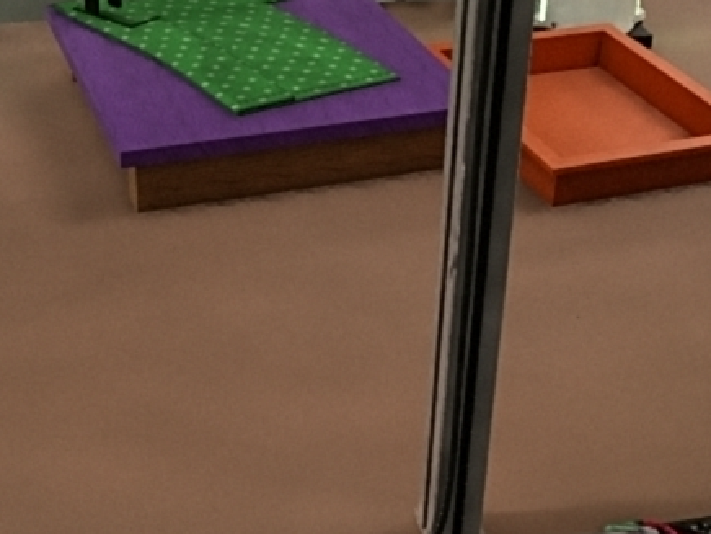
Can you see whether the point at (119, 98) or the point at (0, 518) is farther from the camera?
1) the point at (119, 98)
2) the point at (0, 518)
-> 1) the point at (119, 98)
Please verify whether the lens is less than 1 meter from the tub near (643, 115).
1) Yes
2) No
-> 2) No
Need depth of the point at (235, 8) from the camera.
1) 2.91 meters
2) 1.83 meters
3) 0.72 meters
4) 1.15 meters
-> 2) 1.83 meters
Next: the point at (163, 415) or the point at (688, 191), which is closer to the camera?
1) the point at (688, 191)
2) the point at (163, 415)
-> 2) the point at (163, 415)
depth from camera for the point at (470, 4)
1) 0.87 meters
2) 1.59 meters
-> 1) 0.87 meters
